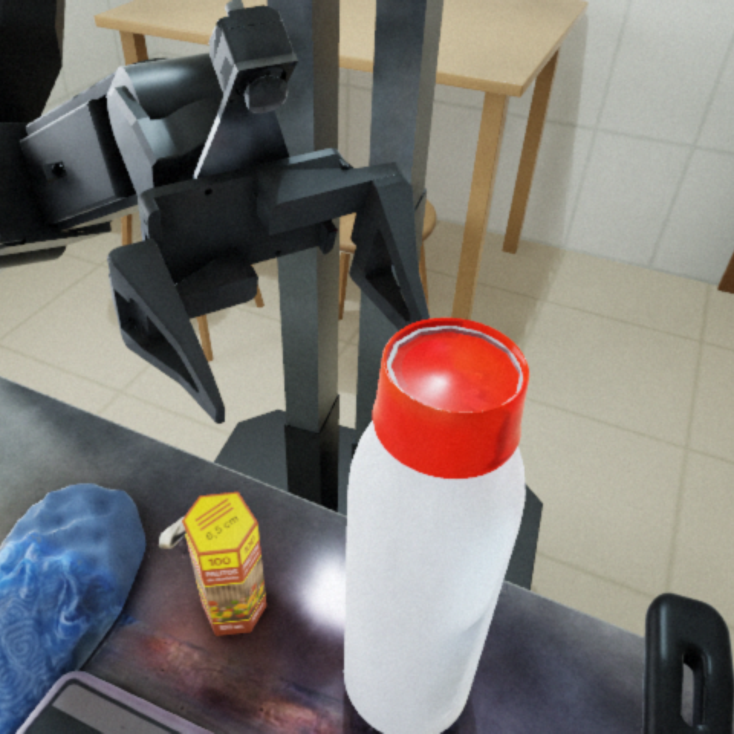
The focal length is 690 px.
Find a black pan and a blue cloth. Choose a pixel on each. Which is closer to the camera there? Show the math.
Black pan: at (678, 639), depth: about 25.6 cm
Blue cloth: at (22, 584), depth: about 37.7 cm
Comparison: 25.6 < 37.7
Answer: black pan
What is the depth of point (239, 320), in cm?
203.4
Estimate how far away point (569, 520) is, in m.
1.502
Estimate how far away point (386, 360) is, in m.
0.220
